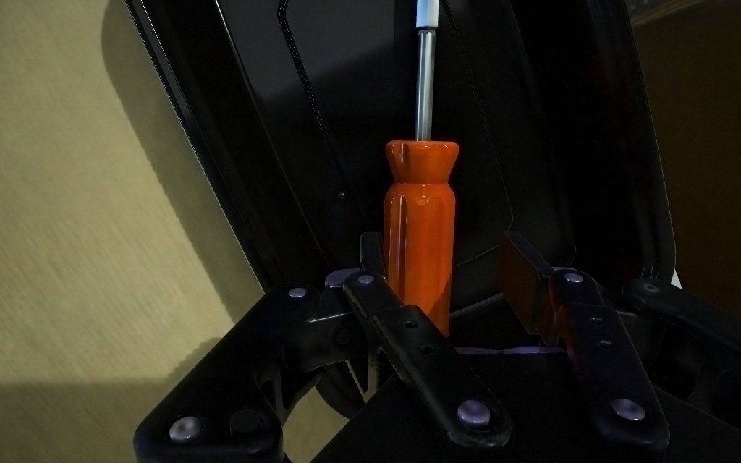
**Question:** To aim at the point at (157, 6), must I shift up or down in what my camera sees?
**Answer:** Shift up.

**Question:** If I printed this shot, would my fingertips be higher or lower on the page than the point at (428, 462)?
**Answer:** In the shot, the fingertips appear higher than the point at (428, 462).

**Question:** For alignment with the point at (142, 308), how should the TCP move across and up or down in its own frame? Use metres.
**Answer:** 0.13 m left and 0.04 m down, roughly.

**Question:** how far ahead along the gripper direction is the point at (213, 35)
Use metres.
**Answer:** 0.03 m forward.

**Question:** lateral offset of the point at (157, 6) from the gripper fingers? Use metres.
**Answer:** I'd say 0.09 m left.

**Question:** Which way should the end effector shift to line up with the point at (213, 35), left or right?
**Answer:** Hmm, left.

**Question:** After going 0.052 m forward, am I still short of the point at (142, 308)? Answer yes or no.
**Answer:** No

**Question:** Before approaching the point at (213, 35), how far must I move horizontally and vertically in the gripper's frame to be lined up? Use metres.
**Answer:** The gripper should go 0.09 m left and 0.08 m up.

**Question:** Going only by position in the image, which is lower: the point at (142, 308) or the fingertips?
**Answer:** The point at (142, 308) is lower in the image.

